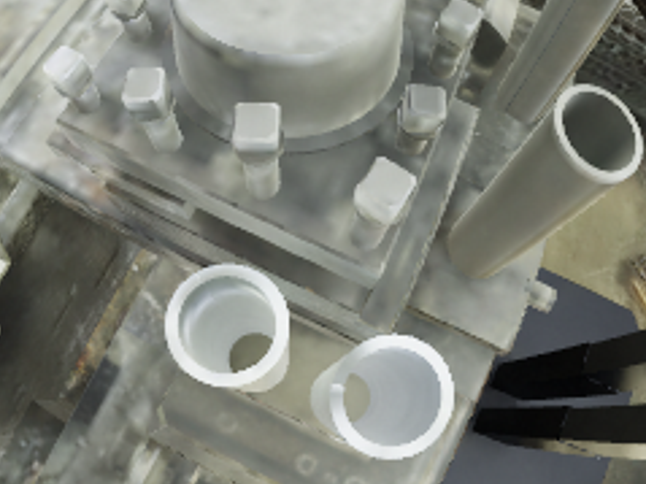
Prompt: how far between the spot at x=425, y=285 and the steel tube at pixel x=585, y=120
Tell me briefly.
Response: It comes to 15.9 cm.

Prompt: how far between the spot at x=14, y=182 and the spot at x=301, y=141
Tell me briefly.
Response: It comes to 33.1 cm.

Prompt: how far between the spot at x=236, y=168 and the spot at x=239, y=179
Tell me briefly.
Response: It comes to 0.5 cm.

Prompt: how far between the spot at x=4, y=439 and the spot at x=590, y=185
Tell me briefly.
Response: It comes to 62.7 cm.

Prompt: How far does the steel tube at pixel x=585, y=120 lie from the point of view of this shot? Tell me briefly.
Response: Looks like 22.4 cm.

